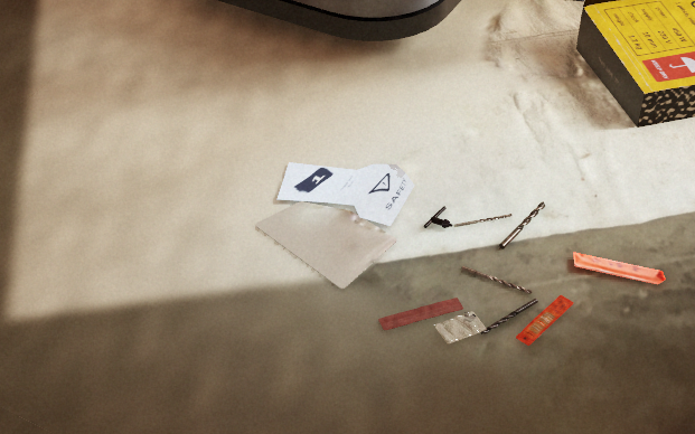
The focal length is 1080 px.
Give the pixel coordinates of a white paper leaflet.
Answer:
[381, 181]

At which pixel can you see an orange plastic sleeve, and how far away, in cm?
(602, 266), 153.3 cm

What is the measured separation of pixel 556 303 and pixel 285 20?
2.524 ft

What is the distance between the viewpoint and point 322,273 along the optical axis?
1532 millimetres

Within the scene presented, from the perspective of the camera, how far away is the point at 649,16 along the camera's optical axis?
1.875 meters

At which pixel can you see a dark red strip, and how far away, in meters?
(395, 323), 1.461 meters

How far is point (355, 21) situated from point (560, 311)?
0.673 m

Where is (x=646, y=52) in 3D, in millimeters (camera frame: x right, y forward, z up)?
(501, 1807, 277)

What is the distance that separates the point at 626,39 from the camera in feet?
5.999

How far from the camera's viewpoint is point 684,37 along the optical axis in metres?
1.835

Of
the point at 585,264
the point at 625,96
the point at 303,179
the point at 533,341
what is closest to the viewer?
the point at 533,341

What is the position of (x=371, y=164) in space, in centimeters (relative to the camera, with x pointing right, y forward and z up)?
(3.7, 170.8, 8.2)

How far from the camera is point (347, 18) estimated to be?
6.145ft

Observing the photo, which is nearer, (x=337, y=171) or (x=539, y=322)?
(x=539, y=322)

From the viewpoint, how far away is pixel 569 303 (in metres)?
1.487

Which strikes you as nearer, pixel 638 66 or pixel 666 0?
pixel 638 66

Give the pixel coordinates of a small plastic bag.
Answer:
(448, 333)

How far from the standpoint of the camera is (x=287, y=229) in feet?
5.248

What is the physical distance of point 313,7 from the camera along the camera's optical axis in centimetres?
189.8

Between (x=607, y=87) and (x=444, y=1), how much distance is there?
1.062 feet

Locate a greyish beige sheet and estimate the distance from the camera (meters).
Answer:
(339, 241), 1.581 meters

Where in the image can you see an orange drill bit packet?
(551, 314)

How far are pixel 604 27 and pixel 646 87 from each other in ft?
0.540
